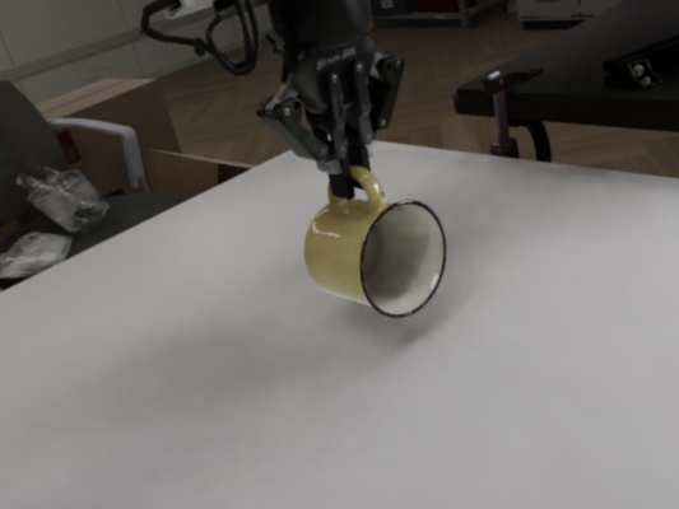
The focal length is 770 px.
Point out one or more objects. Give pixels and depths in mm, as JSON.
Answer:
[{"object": "cup", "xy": [394, 267], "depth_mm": 688}, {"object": "crumpled bag", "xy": [59, 204], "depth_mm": 1907}]

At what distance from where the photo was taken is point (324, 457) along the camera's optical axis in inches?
21.75

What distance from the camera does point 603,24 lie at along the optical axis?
117.9 centimetres

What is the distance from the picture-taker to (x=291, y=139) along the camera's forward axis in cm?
57.3

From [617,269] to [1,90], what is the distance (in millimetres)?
1859

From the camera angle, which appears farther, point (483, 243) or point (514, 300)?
point (483, 243)

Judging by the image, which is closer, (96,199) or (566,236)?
(566,236)

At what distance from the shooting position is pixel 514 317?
65.6cm

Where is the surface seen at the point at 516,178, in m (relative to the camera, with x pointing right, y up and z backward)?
(0.210, 0.090, -0.915)

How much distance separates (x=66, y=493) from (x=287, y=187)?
0.572 meters

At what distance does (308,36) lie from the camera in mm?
540

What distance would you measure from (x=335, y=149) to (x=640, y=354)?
0.902 ft

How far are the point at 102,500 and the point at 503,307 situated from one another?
36.1 centimetres

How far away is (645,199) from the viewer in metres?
0.794

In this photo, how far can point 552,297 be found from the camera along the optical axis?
0.671m

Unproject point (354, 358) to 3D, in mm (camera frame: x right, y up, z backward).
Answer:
(13, -88, -656)

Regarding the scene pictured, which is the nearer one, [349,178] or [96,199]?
[349,178]

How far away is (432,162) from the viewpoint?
1027 millimetres
